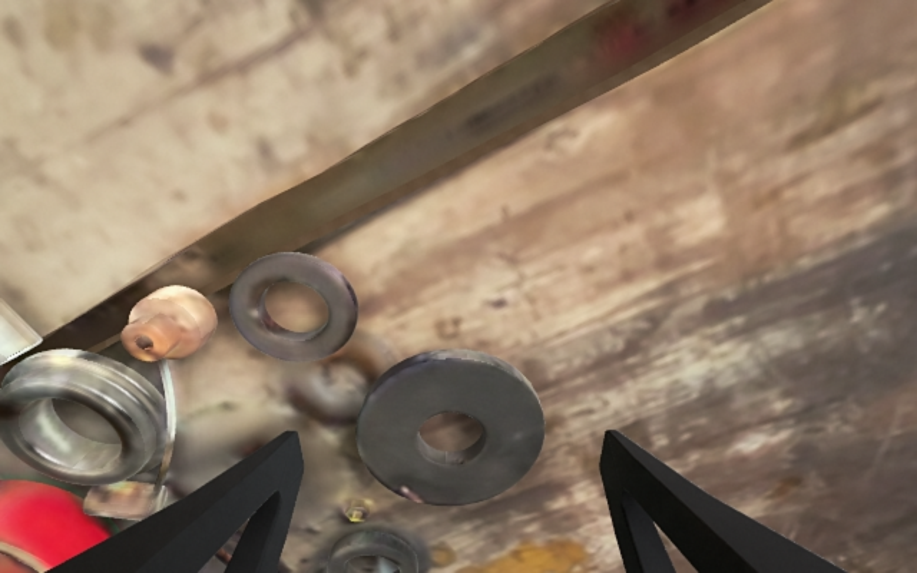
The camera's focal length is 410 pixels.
To bring the fingertips to point (410, 555), the gripper must move 1.5 cm left, 5.5 cm down and 0.6 cm forward.
Seen from the hand camera, aiming at point (459, 461) calls for a shift down.
Looking down the gripper's axis, the fingertips are behind point (459, 461) by 0.5 cm.
From the hand camera's perspective, point (142, 380) is offset from the gripper centerline by 1.8 cm up.
To line up with point (142, 380), the gripper must shift left.
The range from the camera to point (142, 380) is 11.2 cm.
